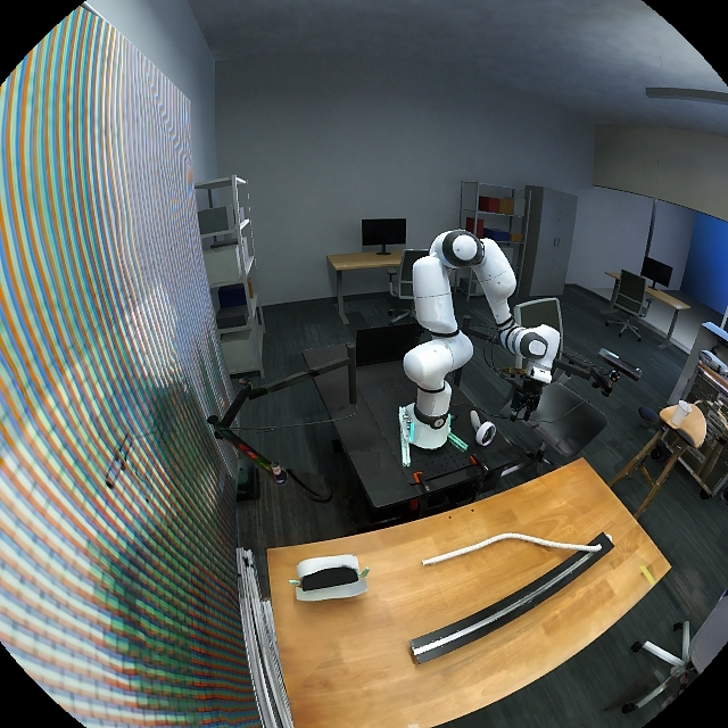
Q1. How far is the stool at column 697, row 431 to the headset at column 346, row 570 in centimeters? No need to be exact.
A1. approx. 193 cm

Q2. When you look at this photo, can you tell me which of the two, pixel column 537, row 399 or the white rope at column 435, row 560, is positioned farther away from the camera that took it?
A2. pixel column 537, row 399

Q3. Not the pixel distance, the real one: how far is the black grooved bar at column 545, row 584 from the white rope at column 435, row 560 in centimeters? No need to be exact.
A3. approx. 32 cm

